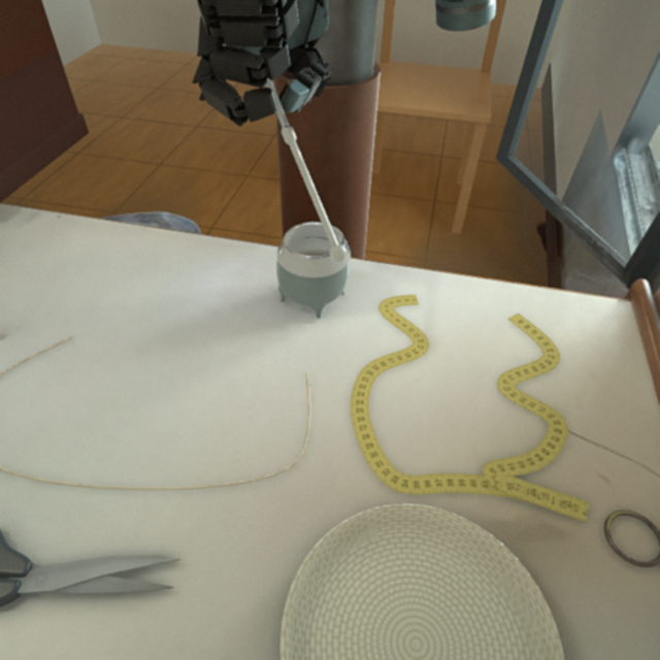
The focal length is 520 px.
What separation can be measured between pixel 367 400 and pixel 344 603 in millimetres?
187

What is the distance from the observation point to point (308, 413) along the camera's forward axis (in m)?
0.496

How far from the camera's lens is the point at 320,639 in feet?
1.174

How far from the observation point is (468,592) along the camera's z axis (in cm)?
38.3

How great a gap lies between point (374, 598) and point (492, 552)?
0.312ft

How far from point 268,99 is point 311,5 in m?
0.115

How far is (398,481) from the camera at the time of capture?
447 millimetres

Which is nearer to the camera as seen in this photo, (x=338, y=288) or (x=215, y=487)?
(x=215, y=487)

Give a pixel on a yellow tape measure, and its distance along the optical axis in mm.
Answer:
[496,472], 451 mm

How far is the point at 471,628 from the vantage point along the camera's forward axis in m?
0.366

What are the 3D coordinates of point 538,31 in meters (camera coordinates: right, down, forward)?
(0.456, -0.652, 1.128)

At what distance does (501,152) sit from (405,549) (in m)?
1.191

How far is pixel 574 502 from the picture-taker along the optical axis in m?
0.436

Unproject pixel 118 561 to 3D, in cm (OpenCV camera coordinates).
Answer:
(-16.0, 17.5, 39.0)

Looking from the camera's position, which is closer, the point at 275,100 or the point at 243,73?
the point at 243,73

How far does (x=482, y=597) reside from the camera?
14.96 inches

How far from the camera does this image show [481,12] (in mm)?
534

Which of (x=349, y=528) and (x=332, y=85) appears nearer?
(x=349, y=528)

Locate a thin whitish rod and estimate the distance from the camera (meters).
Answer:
[338,254], 0.457 meters
